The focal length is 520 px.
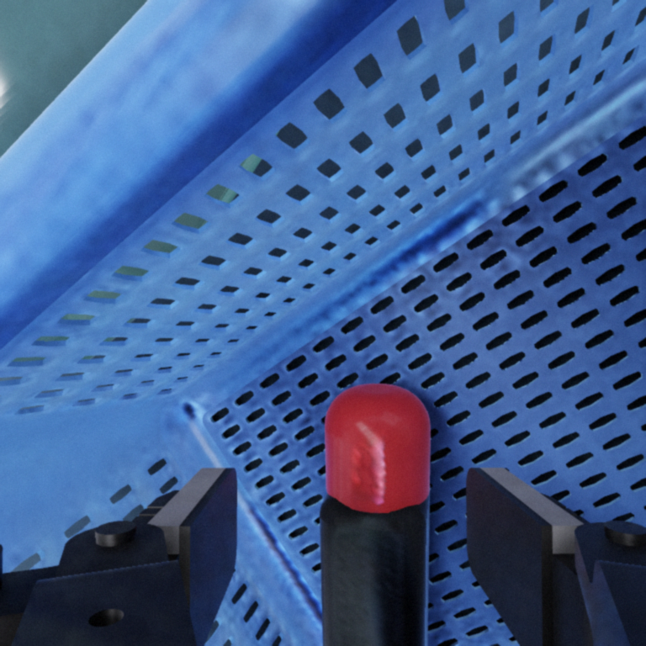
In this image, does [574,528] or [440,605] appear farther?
[440,605]

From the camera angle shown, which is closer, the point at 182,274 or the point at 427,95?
the point at 182,274

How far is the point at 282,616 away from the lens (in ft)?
0.600

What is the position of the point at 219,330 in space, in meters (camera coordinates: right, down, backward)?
(-0.029, 0.002, -0.144)

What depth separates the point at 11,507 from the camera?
136 mm

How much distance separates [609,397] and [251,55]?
0.139 meters

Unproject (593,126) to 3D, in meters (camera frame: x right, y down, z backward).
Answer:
(0.073, -0.053, -0.140)

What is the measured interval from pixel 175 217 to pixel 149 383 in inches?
3.29

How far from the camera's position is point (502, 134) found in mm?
124

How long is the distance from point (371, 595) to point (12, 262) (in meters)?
0.124

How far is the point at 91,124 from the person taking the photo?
0.068m

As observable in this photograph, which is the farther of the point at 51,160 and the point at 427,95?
the point at 427,95

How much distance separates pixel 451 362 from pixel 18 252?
12.2 centimetres

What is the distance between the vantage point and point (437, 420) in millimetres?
165

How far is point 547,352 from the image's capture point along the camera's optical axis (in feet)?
0.505

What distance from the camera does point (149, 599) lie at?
0.042 m

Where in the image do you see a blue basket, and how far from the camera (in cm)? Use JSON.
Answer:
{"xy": [74, 218], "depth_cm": 7.4}

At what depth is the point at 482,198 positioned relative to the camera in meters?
0.149
